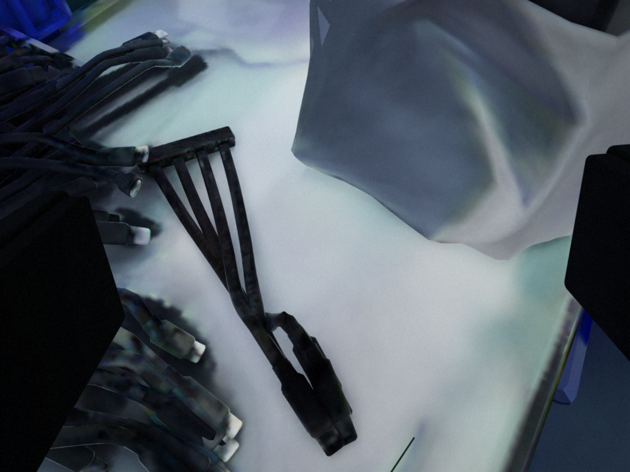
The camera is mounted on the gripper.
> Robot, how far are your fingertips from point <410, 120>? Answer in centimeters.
11.1
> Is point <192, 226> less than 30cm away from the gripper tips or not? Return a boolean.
true
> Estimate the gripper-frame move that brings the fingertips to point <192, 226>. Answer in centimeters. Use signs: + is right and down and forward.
(-6.1, 6.4, 14.1)
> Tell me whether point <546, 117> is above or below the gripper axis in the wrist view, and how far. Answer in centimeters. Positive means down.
-0.3
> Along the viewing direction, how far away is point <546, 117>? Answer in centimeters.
13.8
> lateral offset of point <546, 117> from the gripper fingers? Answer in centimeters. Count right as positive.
6.3
